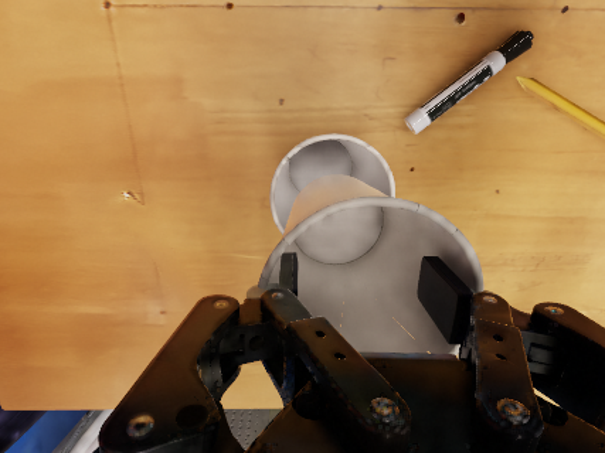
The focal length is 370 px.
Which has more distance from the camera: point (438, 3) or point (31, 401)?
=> point (31, 401)
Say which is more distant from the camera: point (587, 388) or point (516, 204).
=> point (516, 204)
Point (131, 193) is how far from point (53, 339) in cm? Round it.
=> 21
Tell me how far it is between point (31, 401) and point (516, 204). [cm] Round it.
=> 62
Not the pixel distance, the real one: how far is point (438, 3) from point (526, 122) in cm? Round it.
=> 14
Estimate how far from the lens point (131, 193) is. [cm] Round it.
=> 36
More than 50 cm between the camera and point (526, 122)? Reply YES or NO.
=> NO
